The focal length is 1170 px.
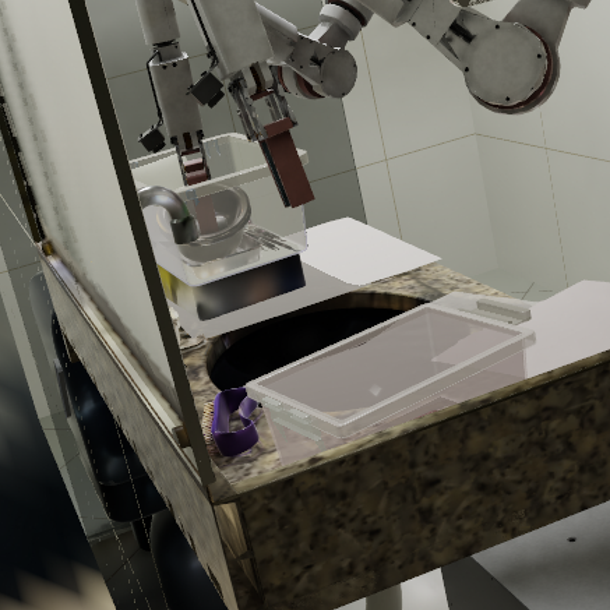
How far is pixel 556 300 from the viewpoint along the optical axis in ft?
3.88

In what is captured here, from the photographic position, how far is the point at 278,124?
959 mm

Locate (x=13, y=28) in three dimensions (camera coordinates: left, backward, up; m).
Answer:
(0.262, -1.041, 0.248)

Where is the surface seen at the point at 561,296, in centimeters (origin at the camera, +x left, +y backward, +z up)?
(-25.9, -119.1, 0.9)

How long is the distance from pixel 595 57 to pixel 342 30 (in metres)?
1.69

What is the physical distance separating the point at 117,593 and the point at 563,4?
6.170 feet

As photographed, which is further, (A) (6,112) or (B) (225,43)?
(A) (6,112)

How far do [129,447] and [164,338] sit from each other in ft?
4.78

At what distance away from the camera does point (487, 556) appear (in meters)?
1.62

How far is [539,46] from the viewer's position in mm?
915

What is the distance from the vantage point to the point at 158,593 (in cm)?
247.4

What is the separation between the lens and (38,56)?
0.93m

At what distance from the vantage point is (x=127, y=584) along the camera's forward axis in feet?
8.33

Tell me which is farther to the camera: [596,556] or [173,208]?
[596,556]

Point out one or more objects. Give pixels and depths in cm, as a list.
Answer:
- white sheet (348, 263): 145.9 cm
- purple nail brush (221, 413): 104.5 cm

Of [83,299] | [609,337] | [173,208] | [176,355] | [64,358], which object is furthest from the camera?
[64,358]

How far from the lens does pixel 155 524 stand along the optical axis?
2411 mm

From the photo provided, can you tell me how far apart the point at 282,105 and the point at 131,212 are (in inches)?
12.70
